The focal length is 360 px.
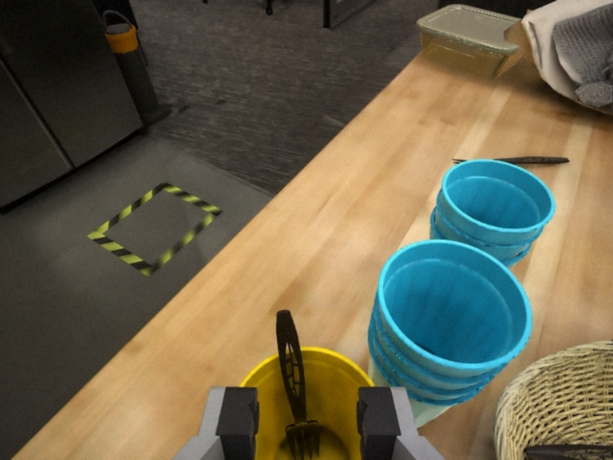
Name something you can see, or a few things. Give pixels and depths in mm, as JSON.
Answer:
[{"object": "blue cup", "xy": [448, 321], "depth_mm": 251}, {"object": "dark fork", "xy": [553, 160], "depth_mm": 510}, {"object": "wicker basket", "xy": [520, 392], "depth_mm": 272}]

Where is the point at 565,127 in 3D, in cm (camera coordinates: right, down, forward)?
(40.6, -16.1, 56.8)

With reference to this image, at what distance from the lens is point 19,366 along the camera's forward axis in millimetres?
1345

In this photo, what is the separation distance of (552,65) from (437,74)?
0.185m

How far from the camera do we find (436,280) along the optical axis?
232 mm

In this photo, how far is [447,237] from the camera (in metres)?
0.273

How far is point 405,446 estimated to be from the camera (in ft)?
0.322

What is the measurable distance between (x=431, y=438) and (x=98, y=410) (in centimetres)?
28.4

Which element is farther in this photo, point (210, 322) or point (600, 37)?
point (600, 37)

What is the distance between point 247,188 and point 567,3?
5.189 ft

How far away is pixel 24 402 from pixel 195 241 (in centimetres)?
84.8

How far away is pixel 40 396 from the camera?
1270 millimetres

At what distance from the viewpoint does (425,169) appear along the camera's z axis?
51.3cm

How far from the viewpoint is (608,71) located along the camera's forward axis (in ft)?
1.791

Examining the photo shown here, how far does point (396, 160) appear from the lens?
52.8 centimetres

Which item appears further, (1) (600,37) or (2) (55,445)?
(1) (600,37)

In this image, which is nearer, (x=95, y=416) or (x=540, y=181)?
(x=540, y=181)

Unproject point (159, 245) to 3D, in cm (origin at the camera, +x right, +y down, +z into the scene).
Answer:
(-69.8, 7.4, 171.8)
